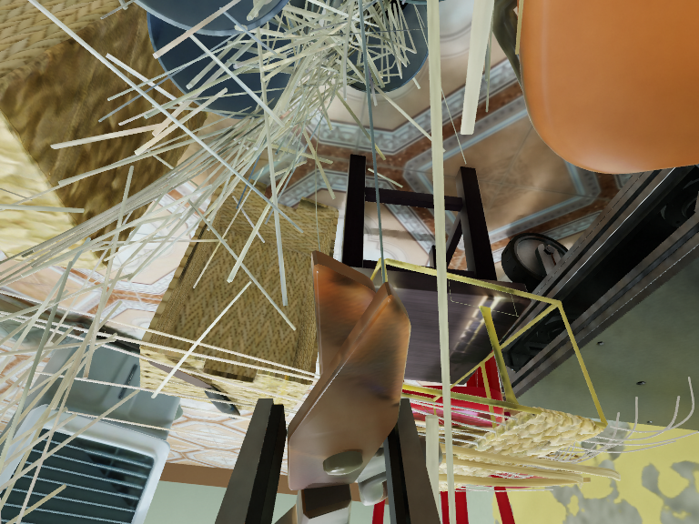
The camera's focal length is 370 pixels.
In image terms, is the reeds at (86, 229) left of the end effector? Yes
Forward distance along the tool axis, fingertips to the reeds at (86, 229)? Use centimeters. Digits only. 13.9
Given the wrist camera frame, should the end effector be moved up or down to point directly at the spot at pixel (366, 478)? down
Do we move right or left to line up with the spot at pixel (48, 65)? left
How much further along its pointing direction must the tool tip go to reach the level of the spot at pixel (366, 478)? Use centimeters. Digits only. 1.4
What's the hand-relative offset to the spot at pixel (478, 78)? Use centimeters. Digits only. Count right and up and forward as positive. [+3.1, +8.4, +1.6]
Left or right: where is the spot at pixel (366, 478) relative to the jaws? right
